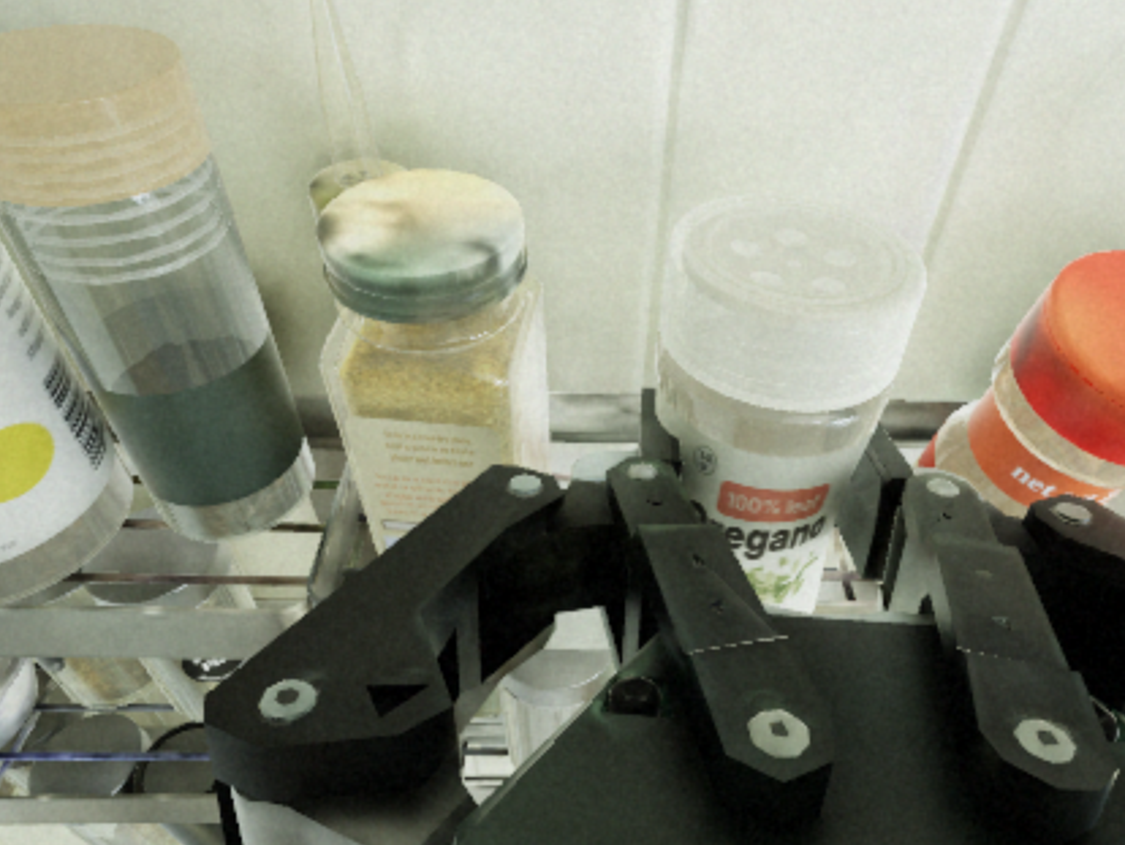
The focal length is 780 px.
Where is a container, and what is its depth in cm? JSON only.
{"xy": [800, 254], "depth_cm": 13.1}
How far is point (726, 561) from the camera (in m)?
0.097
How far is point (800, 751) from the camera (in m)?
0.070
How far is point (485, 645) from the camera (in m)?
0.118
